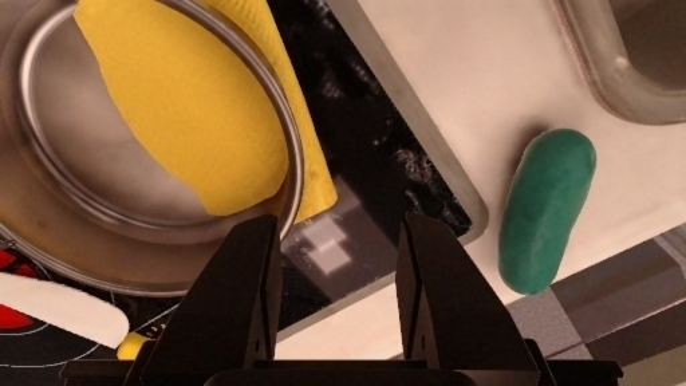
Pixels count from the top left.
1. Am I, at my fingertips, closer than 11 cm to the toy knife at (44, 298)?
No
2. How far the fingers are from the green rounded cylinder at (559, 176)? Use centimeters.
7.8 cm
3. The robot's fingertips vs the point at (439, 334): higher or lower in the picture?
Higher
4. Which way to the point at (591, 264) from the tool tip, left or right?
Right
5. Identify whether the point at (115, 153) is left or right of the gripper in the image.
Left
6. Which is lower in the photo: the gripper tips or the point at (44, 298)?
The point at (44, 298)
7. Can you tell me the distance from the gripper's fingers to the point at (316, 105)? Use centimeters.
5.5 cm
